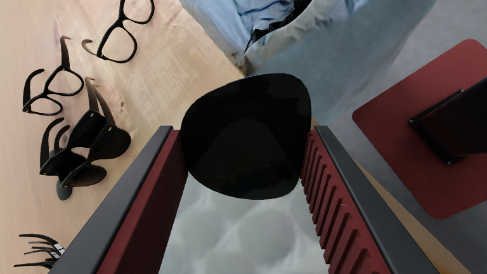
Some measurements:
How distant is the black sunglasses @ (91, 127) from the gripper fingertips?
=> Approximately 354 millimeters.
